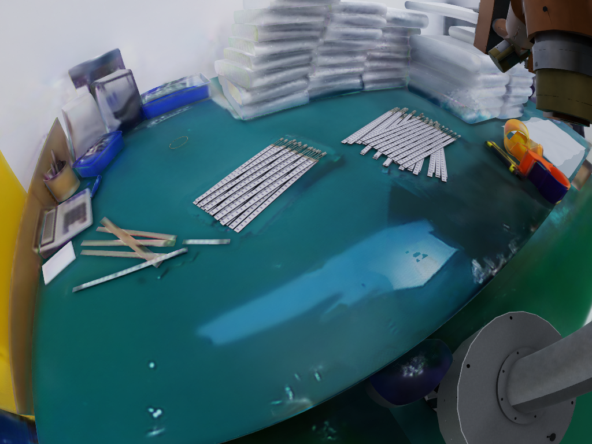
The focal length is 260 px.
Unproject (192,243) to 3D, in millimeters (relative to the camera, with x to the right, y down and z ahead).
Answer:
(-162, 34, 392)

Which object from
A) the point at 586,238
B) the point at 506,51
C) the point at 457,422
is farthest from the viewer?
the point at 586,238

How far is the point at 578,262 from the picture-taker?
1.015m

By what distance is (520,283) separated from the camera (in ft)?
3.351

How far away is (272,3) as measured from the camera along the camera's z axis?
0.474 meters

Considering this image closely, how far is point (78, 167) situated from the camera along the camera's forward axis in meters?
0.545

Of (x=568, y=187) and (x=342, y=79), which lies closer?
(x=568, y=187)

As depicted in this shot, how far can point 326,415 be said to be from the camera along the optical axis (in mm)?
778

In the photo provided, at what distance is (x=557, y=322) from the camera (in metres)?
0.824

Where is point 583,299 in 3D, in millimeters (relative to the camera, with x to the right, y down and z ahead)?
(1740, 471, 848)

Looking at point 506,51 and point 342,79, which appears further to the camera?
point 342,79

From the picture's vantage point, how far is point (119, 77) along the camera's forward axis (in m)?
0.636

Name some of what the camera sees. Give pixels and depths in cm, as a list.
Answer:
- wrapped package [358,55]: 68.0 cm

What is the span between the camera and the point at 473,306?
99.4cm

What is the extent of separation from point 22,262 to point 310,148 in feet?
2.187

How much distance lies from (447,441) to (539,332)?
0.473m

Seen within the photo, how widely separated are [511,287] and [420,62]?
1.169 meters

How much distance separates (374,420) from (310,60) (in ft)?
3.957
